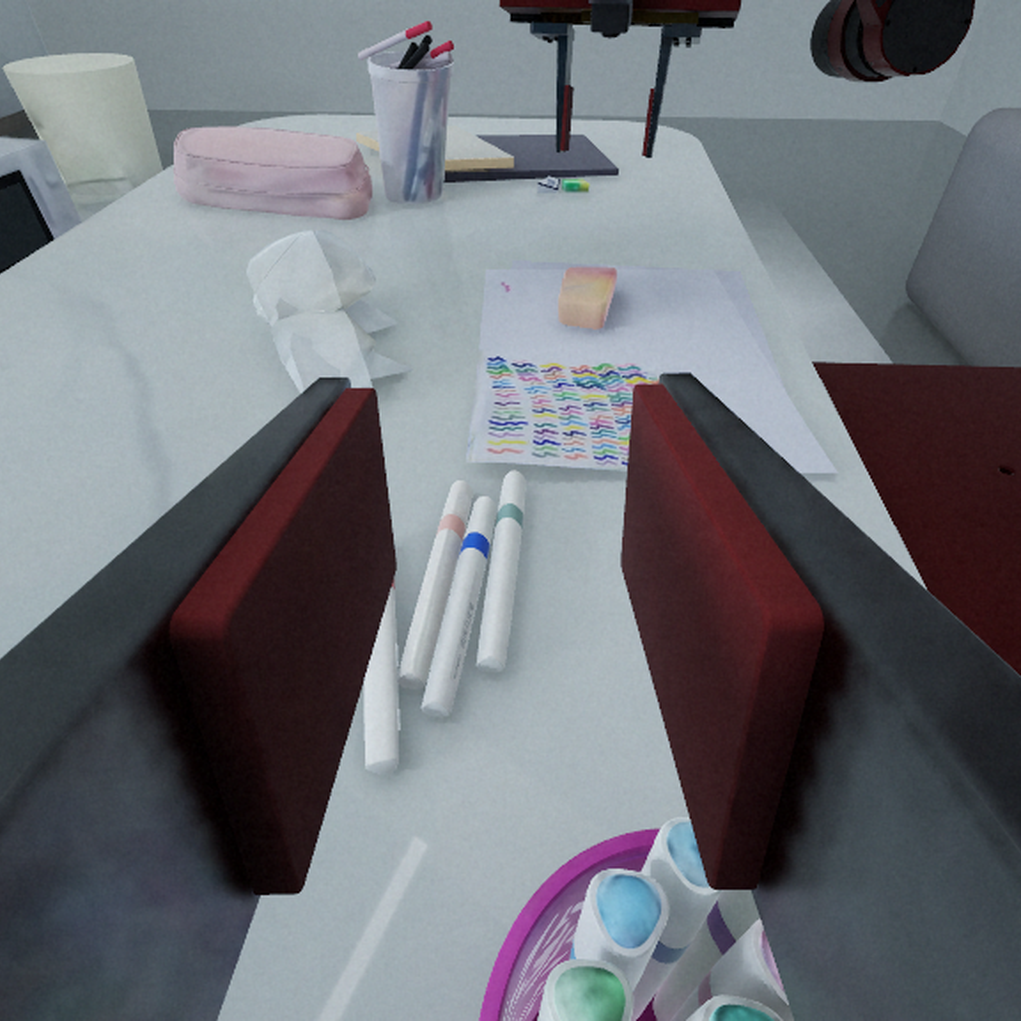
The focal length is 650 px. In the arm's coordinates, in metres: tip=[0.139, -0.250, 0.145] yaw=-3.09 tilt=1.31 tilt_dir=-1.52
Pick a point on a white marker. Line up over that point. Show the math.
White marker: at (431, 596)
Where the gripper would land: (511, 945)
Gap right in the image ≈ -0.036 m
Gap up in the image ≈ 0.134 m
Image right, in the arm's axes = (cos(yaw), sin(yaw)) = (cos(-3.09), sin(-3.09)) = (-0.999, -0.052)
Image up, in the arm's axes = (-sin(yaw), cos(yaw)) = (0.052, -0.999)
Move = gap right × image right + gap up × image up = -0.036 × (-0.999, -0.052) + 0.134 × (0.052, -0.999) = (0.043, -0.132) m
New position = tip + move = (0.139, -0.250) + (0.043, -0.132) = (0.182, -0.382) m
Length of the move = √(0.043² + (-0.132)²) = 0.139 m
Lined up before the move (within 0.02 m)? 0.139 ≥ 0.02, so no
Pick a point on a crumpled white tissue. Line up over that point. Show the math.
Crumpled white tissue: at (300, 282)
Where the gripper would land: (511, 945)
Gap right in the image ≈ -0.148 m
Gap up in the image ≈ 0.387 m
Image right, in the arm's axes = (cos(yaw), sin(yaw)) = (cos(-3.09), sin(-3.09)) = (-0.999, -0.052)
Image up, in the arm's axes = (-sin(yaw), cos(yaw)) = (0.052, -0.999)
Move = gap right × image right + gap up × image up = -0.148 × (-0.999, -0.052) + 0.387 × (0.052, -0.999) = (0.168, -0.379) m
New position = tip + move = (0.139, -0.250) + (0.168, -0.379) = (0.307, -0.629) m
Length of the move = √(0.168² + (-0.379)²) = 0.415 m
Lined up before the move (within 0.02 m)? 0.415 ≥ 0.02, so no
